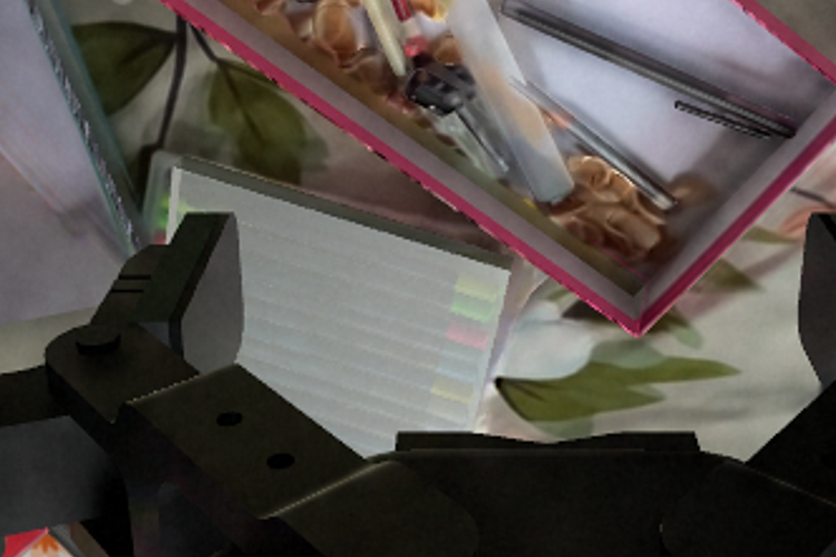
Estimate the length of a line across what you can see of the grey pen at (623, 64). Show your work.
Real span ~ 15.0 cm
Edges: (499, 10), (791, 138)
Span in the image = sqrt((791 - 499)**2 + (138 - 10)**2) = 319 px
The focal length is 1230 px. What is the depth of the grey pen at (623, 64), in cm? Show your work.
Depth = focal length * real span / span in the image = 1230 * 15.0 / 319 = 57.8 cm
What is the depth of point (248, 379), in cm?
12.4
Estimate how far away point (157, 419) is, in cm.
11.7
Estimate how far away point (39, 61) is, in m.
0.572
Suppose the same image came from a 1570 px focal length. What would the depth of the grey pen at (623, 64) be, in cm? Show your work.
Depth = focal length * real span / span in the image = 1570 * 15.0 / 319 = 73.8 cm
